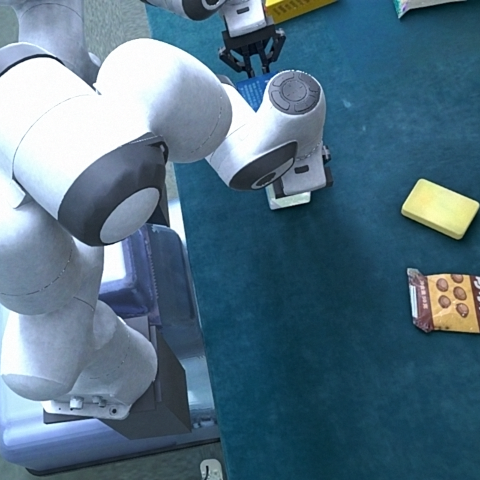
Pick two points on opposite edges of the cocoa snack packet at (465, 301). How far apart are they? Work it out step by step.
Physical size ≈ 9.5 cm
Edge pixels: (465, 331), (466, 275)
Apparent size = √((466 - 465)² + (331 - 275)²) = 56 px
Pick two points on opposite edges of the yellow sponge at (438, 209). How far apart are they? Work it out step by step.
Physical size ≈ 7.7 cm
Edge pixels: (430, 229), (448, 189)
Apparent size = √((448 - 430)² + (229 - 189)²) = 44 px
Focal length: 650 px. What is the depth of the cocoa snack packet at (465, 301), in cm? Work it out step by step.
Distance from the camera = focal length × physical size / apparent size = 650 × 9.5 / 56 = 110.3 cm
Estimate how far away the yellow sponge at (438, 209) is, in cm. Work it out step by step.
Distance from the camera = focal length × physical size / apparent size = 650 × 7.7 / 44 = 113.8 cm
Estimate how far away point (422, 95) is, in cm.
128.3
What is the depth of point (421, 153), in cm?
123.1
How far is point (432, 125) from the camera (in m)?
1.250
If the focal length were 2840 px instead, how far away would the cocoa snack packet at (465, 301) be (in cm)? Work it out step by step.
Distance from the camera = focal length × physical size / apparent size = 2840 × 9.5 / 56 = 481.8 cm
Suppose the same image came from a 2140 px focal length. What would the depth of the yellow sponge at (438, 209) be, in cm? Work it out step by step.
Distance from the camera = focal length × physical size / apparent size = 2140 × 7.7 / 44 = 374.5 cm
